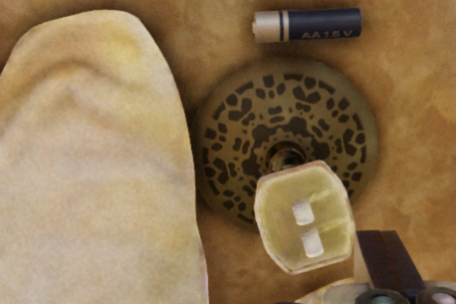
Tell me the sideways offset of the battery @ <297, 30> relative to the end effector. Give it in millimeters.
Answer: 16 to the left
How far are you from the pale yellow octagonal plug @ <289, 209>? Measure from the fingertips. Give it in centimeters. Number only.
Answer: 5.4
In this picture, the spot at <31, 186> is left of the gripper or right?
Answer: left
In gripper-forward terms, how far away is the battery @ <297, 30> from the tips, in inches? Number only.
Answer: 4.9
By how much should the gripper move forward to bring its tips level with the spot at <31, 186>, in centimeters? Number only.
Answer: 9.4
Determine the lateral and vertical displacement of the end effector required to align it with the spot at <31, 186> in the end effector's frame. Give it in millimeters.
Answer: 134 to the left and 10 down
